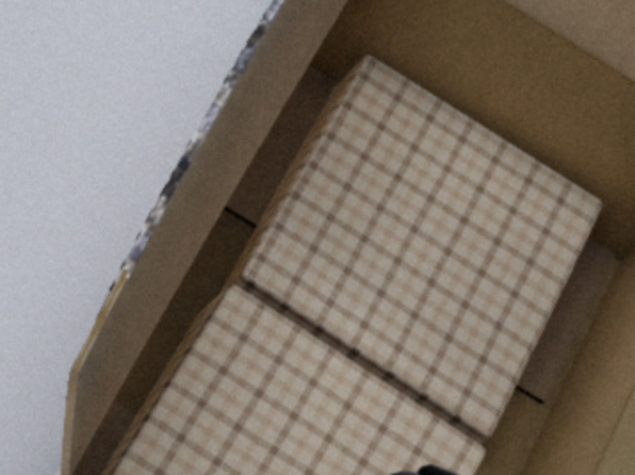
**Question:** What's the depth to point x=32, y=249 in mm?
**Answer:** 856 mm.

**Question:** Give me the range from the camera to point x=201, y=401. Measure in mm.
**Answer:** 816 mm.

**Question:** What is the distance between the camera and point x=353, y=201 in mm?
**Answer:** 860 mm.

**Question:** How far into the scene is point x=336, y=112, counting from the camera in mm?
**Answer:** 872 mm.

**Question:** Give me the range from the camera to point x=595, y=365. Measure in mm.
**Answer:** 863 mm.

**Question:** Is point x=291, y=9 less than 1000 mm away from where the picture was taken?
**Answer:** Yes.

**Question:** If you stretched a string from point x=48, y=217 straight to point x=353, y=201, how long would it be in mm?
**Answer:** 103 mm.

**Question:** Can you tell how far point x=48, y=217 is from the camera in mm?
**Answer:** 862 mm.

